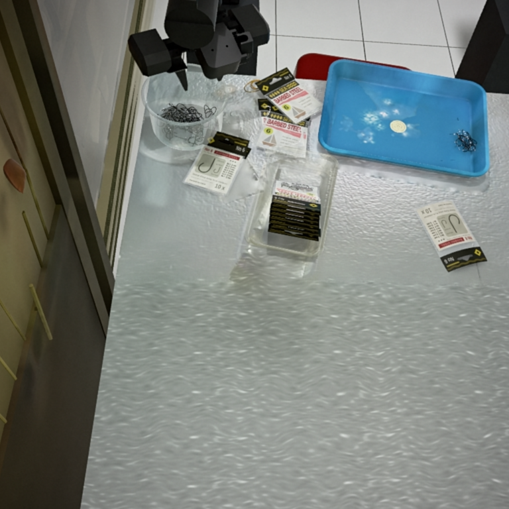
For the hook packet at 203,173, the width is 0.070 m.
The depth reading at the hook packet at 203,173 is 0.940 m.
